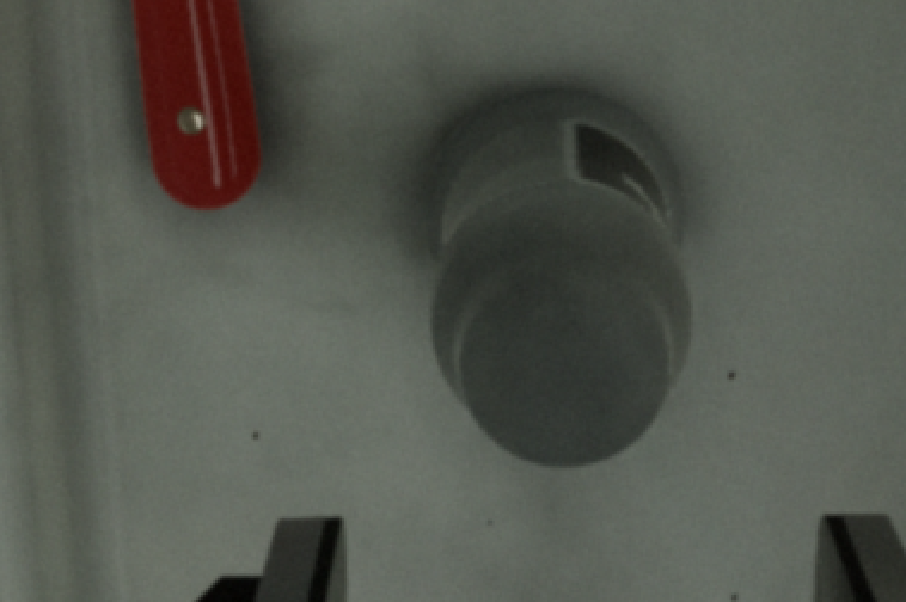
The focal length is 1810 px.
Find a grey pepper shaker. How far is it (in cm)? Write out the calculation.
Position in the image: (591, 342)
Opposite edges: (430, 283), (688, 271)
Span in the image = √((688 - 430)² + (283 - 271)²) = 258 px
True span ≈ 3.6 cm
Depth = focal length × true span / span in the image = 1810 × 3.6 / 258 = 25.3 cm
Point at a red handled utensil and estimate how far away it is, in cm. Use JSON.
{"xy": [211, 163], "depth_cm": 29.3}
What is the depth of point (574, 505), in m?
0.319
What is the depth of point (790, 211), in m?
0.307
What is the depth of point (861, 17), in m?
0.300
